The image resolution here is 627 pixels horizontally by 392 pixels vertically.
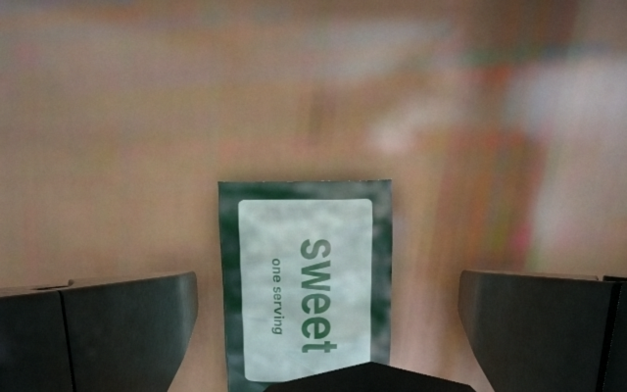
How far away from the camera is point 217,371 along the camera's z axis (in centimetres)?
12.5

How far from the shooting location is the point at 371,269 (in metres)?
0.12

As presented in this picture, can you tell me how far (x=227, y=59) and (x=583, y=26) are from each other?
7.6 cm

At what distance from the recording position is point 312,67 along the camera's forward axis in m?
0.11

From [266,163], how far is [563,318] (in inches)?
2.62

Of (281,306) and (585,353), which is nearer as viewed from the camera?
(585,353)

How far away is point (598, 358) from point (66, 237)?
10.7 centimetres

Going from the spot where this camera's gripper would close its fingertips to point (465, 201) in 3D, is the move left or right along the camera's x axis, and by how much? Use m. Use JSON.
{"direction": "right", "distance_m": 0.032}

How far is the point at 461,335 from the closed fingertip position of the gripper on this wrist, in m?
0.04

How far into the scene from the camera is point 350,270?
0.12 m

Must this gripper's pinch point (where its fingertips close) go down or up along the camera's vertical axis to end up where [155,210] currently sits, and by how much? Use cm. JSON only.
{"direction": "up", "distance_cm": 1.8}

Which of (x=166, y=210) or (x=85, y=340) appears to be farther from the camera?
(x=166, y=210)

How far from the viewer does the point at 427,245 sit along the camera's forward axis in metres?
0.12

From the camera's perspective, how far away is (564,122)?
11.3 centimetres

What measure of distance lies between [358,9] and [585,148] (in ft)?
0.20

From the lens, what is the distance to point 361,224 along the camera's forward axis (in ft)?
0.37

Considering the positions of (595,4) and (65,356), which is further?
(595,4)

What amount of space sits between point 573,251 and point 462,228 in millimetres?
28

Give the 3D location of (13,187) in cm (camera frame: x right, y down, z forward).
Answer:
(-6.7, -0.2, 11.3)

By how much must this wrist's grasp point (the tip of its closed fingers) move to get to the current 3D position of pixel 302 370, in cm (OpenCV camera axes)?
(-0.6, 2.1, 0.6)

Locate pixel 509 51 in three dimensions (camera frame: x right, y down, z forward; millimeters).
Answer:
(42, -31, 109)

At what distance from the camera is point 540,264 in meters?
0.12

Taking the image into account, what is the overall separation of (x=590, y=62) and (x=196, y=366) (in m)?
0.12

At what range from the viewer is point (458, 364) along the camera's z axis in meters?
0.13

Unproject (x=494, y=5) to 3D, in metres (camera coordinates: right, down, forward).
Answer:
(0.038, -0.040, 0.107)
